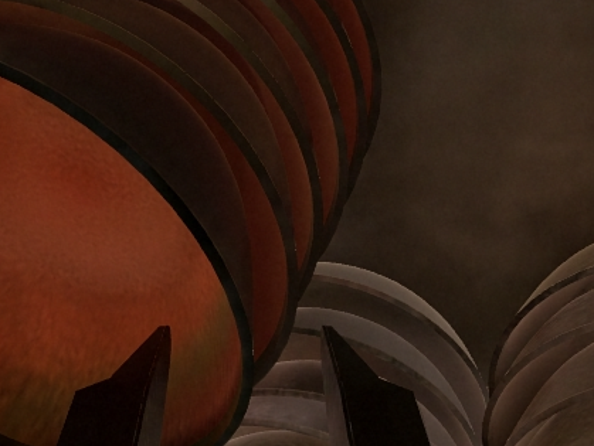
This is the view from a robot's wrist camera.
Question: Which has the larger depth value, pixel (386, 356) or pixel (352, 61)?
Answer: pixel (386, 356)

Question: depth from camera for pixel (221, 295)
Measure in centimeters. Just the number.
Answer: 19.2

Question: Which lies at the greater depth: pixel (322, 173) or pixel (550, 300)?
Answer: pixel (550, 300)

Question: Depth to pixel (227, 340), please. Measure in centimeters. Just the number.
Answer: 18.6

